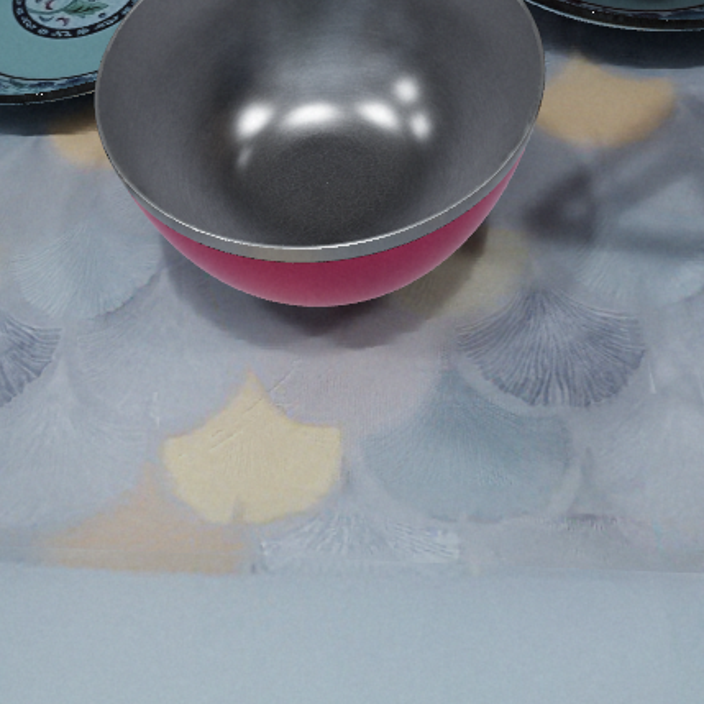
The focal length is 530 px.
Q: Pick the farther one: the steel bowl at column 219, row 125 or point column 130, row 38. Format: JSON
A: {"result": "steel bowl at column 219, row 125"}
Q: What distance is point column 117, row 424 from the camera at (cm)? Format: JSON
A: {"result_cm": 16.9}
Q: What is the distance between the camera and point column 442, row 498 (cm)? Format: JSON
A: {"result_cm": 16.1}
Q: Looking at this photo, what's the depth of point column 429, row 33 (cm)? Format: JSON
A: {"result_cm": 17.6}
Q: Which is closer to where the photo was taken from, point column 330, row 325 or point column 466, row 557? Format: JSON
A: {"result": "point column 466, row 557"}
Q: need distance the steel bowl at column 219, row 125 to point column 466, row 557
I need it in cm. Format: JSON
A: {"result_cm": 16.5}
